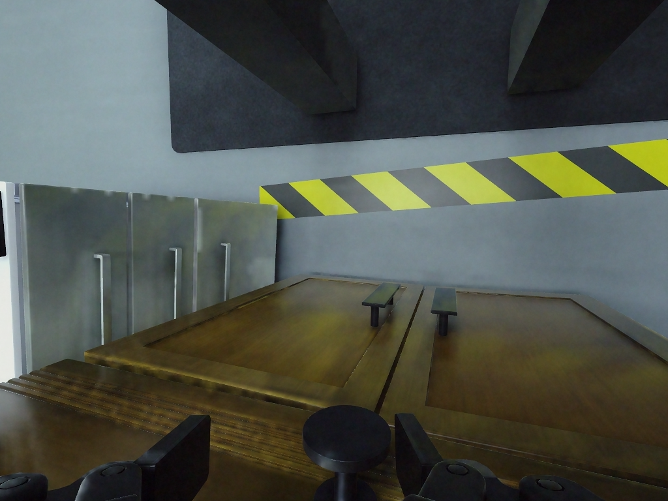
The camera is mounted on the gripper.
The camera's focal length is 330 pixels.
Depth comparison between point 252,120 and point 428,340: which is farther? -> point 252,120
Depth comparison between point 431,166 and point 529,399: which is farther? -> point 431,166
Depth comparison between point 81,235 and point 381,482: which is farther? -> point 81,235
